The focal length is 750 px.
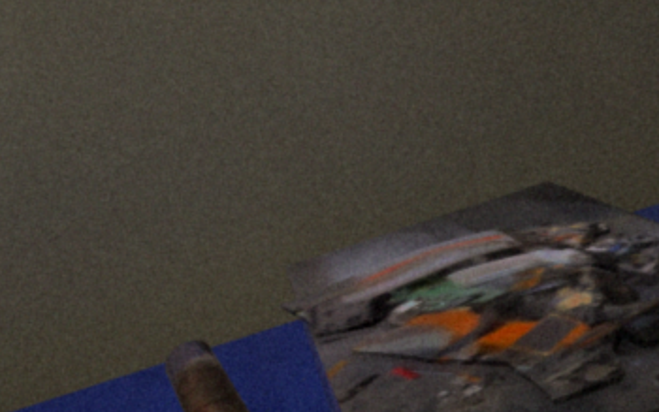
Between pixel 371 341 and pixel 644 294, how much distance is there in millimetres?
117

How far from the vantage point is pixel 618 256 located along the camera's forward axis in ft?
1.15

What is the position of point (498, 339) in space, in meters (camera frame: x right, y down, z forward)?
(0.068, 0.054, 0.305)

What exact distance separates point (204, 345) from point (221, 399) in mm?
37

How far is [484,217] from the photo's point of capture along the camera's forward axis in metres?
0.48

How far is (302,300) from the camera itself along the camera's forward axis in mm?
417

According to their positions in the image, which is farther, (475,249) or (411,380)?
(475,249)

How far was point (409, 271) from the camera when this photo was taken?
39.0 cm

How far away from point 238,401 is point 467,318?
0.344 ft

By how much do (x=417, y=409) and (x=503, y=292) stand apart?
0.08 m

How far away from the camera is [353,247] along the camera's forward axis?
0.49 metres

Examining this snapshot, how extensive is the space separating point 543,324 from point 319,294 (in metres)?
0.14

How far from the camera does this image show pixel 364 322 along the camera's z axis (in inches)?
14.34

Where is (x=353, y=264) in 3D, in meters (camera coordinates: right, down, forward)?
(0.014, 0.036, 0.460)

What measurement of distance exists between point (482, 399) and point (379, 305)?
0.10m

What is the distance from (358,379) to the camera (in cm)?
31.5

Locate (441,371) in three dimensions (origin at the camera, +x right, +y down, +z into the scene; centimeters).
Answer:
(4.5, 6.8, 30.3)

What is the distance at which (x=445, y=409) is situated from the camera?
0.28 m

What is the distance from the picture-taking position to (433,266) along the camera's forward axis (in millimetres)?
385
